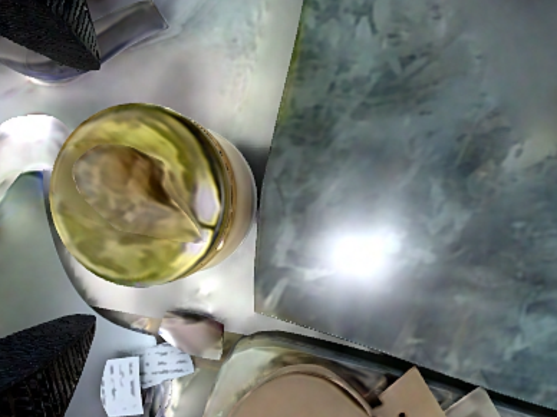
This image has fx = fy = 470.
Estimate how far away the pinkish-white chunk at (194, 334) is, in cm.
29.4
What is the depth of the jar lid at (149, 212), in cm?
21.1
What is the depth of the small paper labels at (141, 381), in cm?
27.6
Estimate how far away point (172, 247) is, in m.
0.211
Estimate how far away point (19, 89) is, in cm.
29.7
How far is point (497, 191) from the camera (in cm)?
24.3
